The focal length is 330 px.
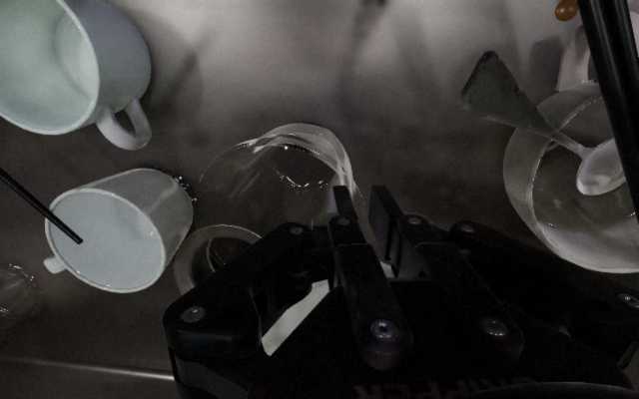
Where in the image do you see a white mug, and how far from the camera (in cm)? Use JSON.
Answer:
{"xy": [139, 238], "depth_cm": 24.0}

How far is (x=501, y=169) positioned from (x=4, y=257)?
480 mm

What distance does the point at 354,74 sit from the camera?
24.3 centimetres

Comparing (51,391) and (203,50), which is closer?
(203,50)

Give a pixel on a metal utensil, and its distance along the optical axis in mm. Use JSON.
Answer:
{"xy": [504, 99], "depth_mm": 130}

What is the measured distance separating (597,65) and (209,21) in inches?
9.26

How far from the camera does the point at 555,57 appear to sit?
0.22m

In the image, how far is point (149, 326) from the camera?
1.160ft

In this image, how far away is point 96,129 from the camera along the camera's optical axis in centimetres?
28.2

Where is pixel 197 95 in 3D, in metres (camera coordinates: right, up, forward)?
(-0.097, 0.083, 0.262)

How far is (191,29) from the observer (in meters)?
0.24

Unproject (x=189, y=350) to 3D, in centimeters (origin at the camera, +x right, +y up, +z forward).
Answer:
(-3.1, -3.6, 7.8)

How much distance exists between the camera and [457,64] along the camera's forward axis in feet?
0.76

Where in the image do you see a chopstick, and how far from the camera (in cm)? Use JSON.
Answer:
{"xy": [605, 69], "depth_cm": 15.1}

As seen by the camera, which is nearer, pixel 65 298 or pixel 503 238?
pixel 503 238

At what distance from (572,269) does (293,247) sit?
8.7 centimetres

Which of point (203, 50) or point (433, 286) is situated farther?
point (203, 50)

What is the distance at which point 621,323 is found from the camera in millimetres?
82

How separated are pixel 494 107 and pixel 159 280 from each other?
334 mm

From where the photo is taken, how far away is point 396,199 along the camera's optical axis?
277mm
